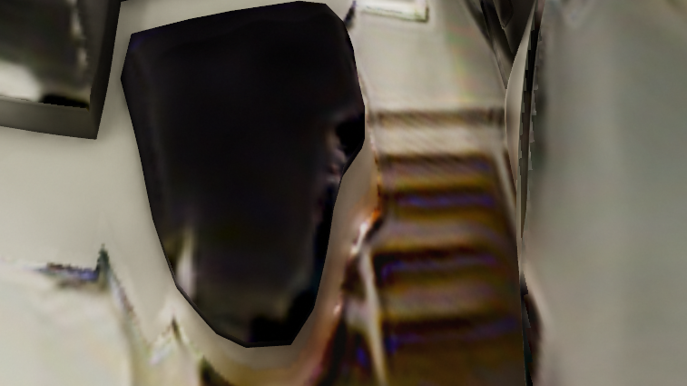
> how far away is the black tapered slab from the camera in this shot
In mm, please. Tell me briefly.
Close to 140 mm.
> width of the black tapered slab in mm? Tell me briefly.
43 mm or so.
